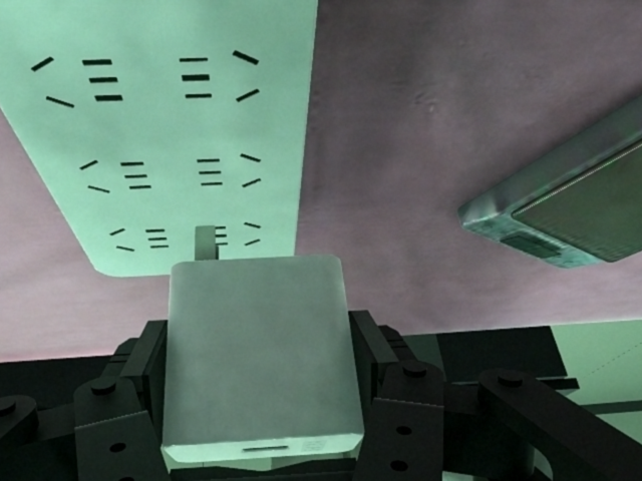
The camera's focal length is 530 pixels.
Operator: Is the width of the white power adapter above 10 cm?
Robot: no
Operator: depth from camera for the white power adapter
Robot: 13.2 cm
